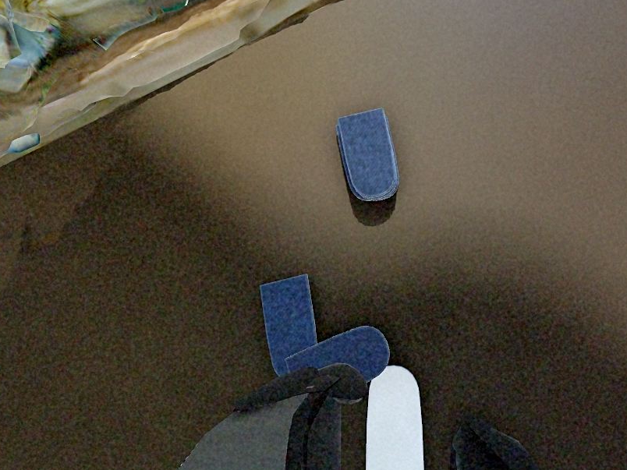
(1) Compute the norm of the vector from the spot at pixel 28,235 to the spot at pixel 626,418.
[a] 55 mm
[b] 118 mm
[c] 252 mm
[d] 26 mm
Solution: [c] 252 mm
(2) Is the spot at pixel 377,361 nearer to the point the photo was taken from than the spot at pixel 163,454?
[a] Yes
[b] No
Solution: [a] Yes
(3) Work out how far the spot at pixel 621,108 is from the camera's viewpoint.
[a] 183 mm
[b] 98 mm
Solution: [b] 98 mm
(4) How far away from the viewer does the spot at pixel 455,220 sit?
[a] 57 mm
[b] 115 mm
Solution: [b] 115 mm
